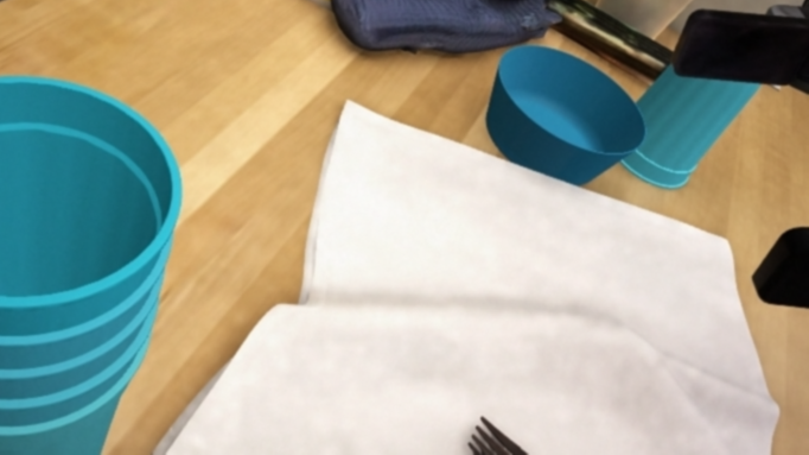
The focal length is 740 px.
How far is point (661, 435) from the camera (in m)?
0.413
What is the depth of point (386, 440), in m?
0.363
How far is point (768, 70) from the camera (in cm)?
23.6
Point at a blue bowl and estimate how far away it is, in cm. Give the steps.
Location: (572, 130)
Edges: (492, 91), (641, 144)
Size in the image = √((641 - 492)² + (144 - 91)²) = 158 px
Real size ≈ 11.6 cm
Depth = focal length · real size / size in the image = 740 · 11.6 / 158 = 54.3 cm
